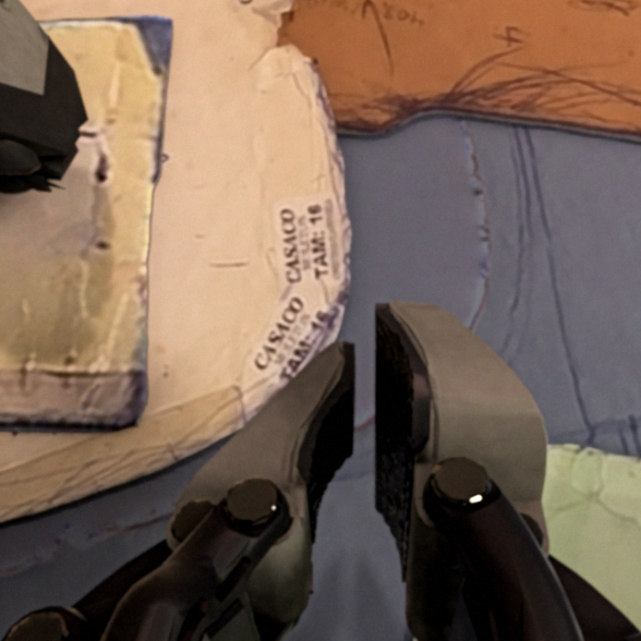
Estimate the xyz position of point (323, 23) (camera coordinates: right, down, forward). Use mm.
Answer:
(2, -117, 236)

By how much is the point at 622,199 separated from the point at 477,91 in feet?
0.224

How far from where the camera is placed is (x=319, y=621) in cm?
18.6

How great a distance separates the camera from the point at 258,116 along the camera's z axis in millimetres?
227

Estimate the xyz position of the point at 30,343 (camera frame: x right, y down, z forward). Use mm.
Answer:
(-101, 8, 213)

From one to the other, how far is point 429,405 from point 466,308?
5.09 inches

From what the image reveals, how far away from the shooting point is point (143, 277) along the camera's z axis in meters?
0.215

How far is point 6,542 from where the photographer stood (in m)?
0.203

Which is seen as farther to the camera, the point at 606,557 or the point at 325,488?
the point at 606,557

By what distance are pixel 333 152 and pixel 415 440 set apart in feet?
0.520

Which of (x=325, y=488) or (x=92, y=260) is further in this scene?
(x=92, y=260)

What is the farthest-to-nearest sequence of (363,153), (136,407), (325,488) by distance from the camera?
(363,153), (136,407), (325,488)

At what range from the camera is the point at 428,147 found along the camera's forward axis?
0.731 feet

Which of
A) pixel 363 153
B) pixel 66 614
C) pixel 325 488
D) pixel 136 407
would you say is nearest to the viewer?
pixel 66 614

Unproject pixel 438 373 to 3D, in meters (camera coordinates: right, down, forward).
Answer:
(0.018, 0.008, 0.085)

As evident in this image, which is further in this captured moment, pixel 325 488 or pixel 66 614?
pixel 325 488

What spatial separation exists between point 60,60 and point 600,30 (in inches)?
7.69

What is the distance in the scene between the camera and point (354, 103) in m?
0.227

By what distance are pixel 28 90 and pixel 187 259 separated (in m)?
0.069

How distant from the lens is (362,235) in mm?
217

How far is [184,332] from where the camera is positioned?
210 millimetres

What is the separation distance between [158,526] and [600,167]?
205mm

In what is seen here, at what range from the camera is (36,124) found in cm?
16.9
